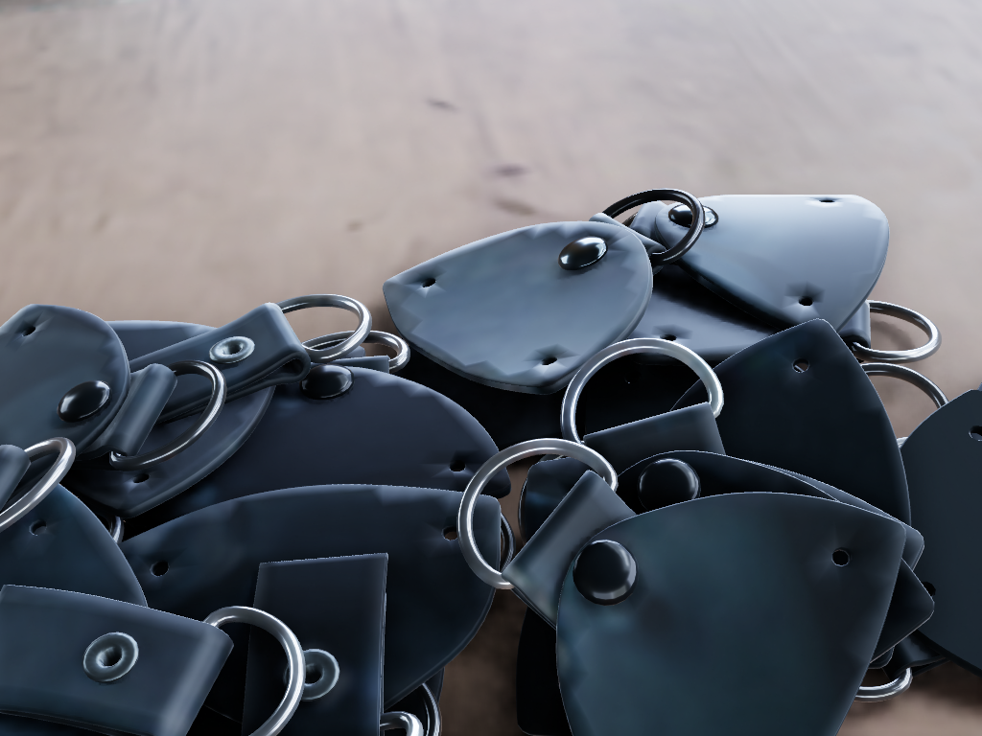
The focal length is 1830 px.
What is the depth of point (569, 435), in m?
0.242
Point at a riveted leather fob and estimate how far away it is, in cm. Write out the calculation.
Position in the image: (680, 636)
Edges: (468, 564), (872, 656)
Span in the image = √((872 - 468)² + (656 - 564)²) = 414 px
True span ≈ 5.0 cm
Distance from the camera = focal length · true span / span in the image = 1830 · 5.0 / 414 = 22.1 cm
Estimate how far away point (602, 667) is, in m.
0.220
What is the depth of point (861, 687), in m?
0.232
